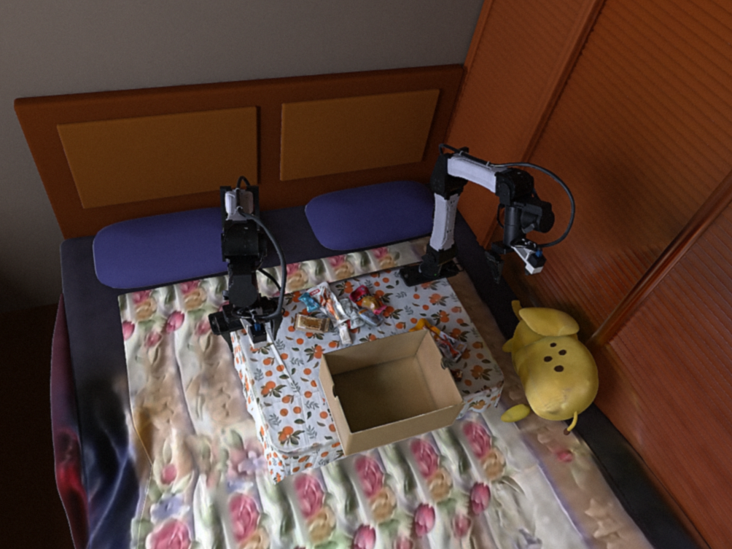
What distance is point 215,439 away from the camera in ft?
5.567

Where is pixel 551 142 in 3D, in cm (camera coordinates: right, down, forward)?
(63.7, -45.3, 194.2)

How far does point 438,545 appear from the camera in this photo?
5.261 ft

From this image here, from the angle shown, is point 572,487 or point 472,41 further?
point 472,41

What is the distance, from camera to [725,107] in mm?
1362

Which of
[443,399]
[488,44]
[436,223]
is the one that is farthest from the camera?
[488,44]

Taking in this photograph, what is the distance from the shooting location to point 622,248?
1735mm

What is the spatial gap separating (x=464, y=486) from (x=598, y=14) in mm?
1461

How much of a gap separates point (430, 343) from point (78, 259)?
1.336 meters

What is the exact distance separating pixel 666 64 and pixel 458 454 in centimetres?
126.1

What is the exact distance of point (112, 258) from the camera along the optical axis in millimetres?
1956

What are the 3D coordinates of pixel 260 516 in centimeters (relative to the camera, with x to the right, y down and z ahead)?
(-29.2, 67.2, 157.7)

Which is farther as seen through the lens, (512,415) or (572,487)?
(512,415)

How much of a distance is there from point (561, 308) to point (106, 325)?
1.584 m

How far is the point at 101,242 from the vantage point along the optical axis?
2012mm

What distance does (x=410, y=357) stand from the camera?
166.2 cm

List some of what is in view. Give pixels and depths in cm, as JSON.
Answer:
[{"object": "yellow plush toy", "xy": [555, 388], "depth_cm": 168.6}, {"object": "white meat snack pack", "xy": [323, 299], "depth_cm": 173.3}, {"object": "pink snack pack", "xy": [366, 299], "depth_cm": 174.4}, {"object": "brown cardboard box", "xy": [380, 372], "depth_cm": 161.5}, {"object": "bed pillow", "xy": [173, 258], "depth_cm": 199.3}]

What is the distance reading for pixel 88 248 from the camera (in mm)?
2099
